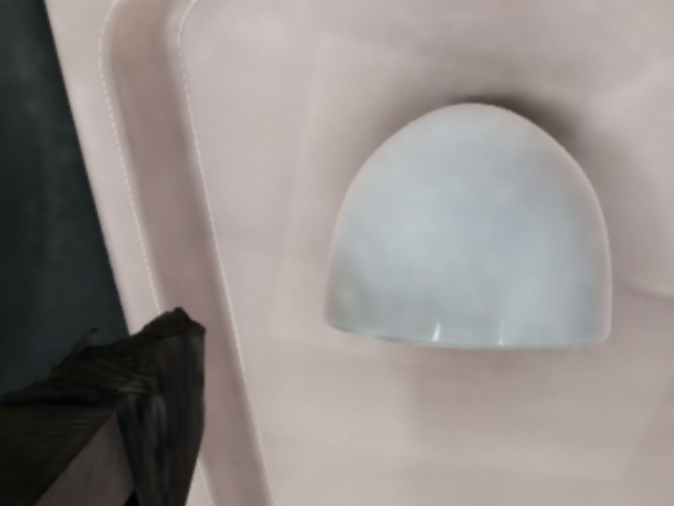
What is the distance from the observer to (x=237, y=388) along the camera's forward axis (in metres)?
0.209

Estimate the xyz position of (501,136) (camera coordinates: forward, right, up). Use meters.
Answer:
(0.163, 0.021, 0.015)

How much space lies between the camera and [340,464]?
0.218 meters

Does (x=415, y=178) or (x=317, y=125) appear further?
(x=317, y=125)

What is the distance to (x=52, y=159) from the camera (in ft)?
0.628

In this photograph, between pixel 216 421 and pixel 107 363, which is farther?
pixel 216 421

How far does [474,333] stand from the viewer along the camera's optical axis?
0.156 meters

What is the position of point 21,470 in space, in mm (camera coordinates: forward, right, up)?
(101, -24, -17)

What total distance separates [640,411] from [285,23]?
8.7 centimetres

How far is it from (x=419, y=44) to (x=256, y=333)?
0.177ft

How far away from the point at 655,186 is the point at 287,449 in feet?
0.243

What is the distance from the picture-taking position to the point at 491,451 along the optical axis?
216 millimetres

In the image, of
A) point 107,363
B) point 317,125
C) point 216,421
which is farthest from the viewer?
point 216,421

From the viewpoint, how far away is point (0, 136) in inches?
7.46

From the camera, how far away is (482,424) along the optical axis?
0.699 ft

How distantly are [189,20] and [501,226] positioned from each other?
0.053 metres

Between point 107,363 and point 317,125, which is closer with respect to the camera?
point 107,363

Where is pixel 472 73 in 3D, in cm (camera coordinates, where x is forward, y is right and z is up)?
(18.0, 1.9, 2.5)

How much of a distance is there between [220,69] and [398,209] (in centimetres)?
3.7

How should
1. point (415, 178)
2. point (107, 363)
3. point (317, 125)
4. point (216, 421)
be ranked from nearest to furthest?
point (107, 363)
point (415, 178)
point (317, 125)
point (216, 421)

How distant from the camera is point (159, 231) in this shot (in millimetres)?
185

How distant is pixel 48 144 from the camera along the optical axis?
19.0cm
